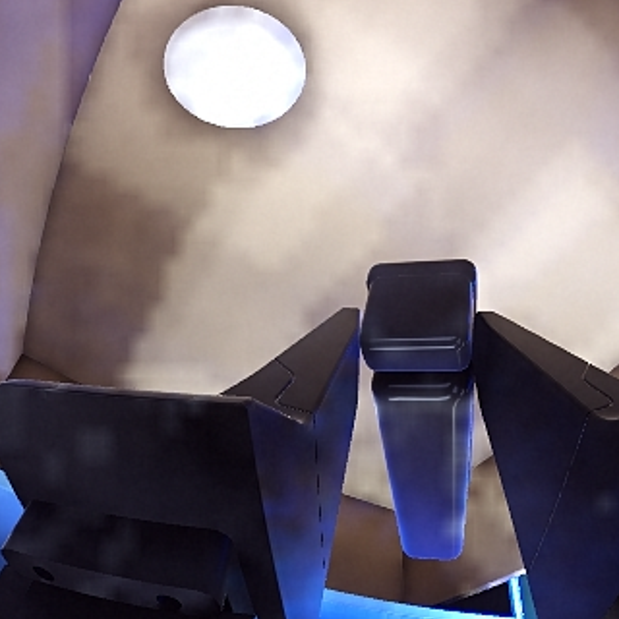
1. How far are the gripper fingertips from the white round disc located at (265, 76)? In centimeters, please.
~11.2 centimeters
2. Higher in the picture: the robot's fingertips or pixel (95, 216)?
pixel (95, 216)
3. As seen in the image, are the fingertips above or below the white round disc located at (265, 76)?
below
